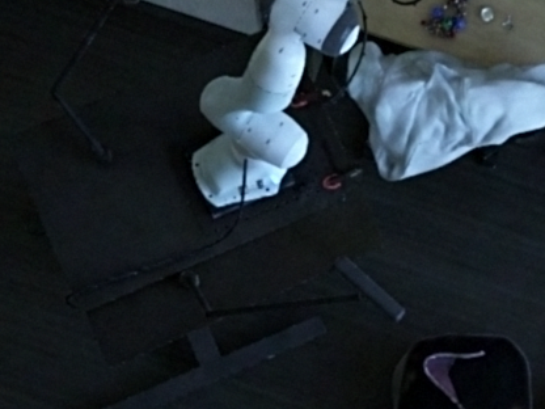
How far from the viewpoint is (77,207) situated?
14.708ft

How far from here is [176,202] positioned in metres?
4.48

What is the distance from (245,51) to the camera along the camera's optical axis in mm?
4550

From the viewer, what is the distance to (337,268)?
3.89m

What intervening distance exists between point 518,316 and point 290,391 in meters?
0.65

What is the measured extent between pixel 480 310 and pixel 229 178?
42.59 inches

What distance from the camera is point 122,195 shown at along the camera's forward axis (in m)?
4.49

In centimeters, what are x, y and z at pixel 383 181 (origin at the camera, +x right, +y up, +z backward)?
(30.3, 6.3, -523.6)

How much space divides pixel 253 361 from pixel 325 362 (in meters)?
0.22

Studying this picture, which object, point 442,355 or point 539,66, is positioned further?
point 442,355

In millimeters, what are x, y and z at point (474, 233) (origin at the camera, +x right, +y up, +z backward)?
(550, -80, -5201)

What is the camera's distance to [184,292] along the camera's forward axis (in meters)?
4.45

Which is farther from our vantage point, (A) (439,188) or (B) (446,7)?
(A) (439,188)

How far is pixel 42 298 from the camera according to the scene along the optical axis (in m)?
5.20

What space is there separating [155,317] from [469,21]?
101.7cm

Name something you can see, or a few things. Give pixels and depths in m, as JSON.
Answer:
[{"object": "crumpled cloth", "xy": [418, 105], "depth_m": 4.311}]

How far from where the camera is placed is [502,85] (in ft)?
14.06

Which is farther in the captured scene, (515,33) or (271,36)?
(515,33)
